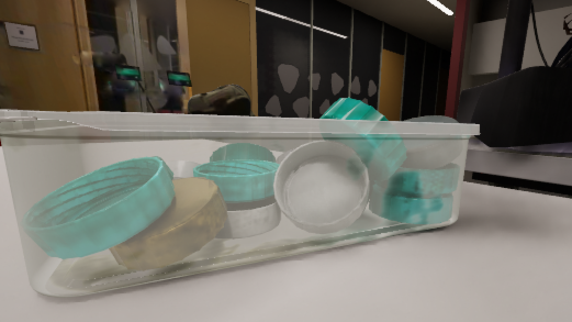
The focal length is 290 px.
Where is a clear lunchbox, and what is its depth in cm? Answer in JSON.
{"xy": [100, 220], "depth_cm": 7.8}
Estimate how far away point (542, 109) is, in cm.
25.4
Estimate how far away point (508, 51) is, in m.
0.52
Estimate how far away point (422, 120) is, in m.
0.15
